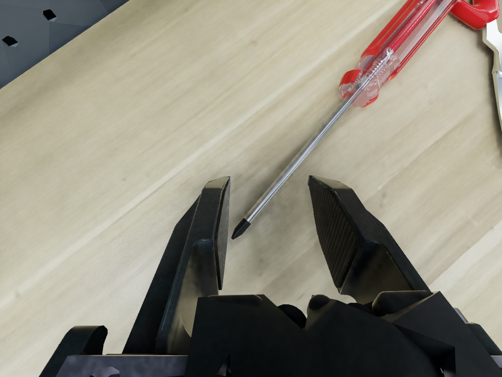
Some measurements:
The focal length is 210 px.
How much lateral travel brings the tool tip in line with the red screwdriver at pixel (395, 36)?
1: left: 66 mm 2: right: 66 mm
2

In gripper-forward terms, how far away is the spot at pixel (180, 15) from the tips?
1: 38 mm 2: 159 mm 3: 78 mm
3

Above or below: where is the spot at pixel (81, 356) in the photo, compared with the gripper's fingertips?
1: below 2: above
1

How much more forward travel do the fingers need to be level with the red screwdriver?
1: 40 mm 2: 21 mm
1

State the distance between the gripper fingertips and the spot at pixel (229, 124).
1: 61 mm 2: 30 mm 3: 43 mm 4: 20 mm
3

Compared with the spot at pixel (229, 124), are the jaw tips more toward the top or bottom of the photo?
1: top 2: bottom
2

